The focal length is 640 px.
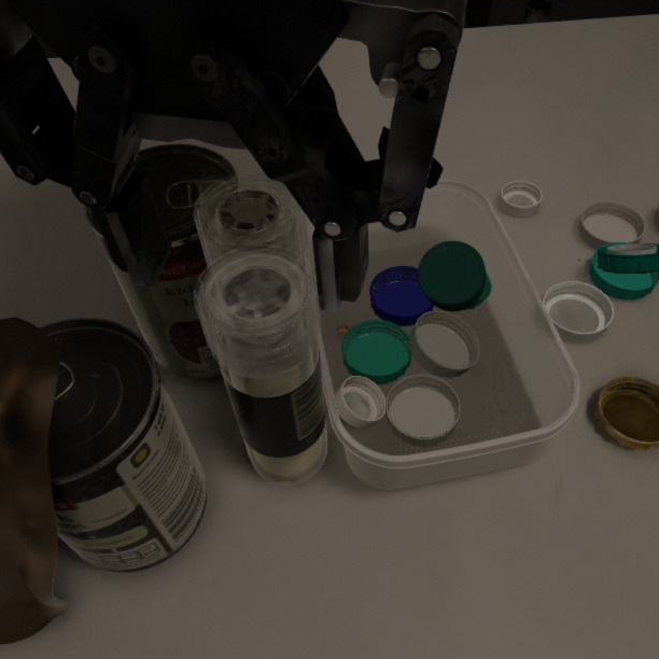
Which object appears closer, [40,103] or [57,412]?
[40,103]

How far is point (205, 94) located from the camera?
0.151 metres

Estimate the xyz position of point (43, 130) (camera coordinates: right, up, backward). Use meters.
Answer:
(-0.089, 0.062, -0.200)

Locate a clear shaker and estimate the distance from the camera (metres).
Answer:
(249, 290), 0.238 metres

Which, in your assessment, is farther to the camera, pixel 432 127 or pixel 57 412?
pixel 57 412

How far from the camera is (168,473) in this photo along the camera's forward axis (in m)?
0.271

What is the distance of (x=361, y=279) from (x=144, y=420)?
0.321ft

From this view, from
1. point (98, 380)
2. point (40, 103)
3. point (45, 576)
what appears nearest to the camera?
point (40, 103)

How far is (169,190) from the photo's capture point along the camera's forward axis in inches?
12.51

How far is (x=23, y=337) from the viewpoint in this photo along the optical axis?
0.601ft

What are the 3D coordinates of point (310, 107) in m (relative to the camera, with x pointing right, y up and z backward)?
(-0.005, 0.063, -0.183)

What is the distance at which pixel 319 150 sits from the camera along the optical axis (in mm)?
173

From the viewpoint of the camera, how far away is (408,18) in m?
0.140

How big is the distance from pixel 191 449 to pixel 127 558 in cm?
5.6

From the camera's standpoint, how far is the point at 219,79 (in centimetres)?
14.7

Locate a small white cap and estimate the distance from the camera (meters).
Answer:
(351, 397), 0.351 meters

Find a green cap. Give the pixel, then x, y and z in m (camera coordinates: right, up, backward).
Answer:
(462, 277), at (0.076, 0.030, -0.369)

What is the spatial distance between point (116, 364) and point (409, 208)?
5.75 inches

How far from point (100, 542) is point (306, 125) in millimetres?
199

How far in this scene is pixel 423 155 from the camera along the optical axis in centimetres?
15.9
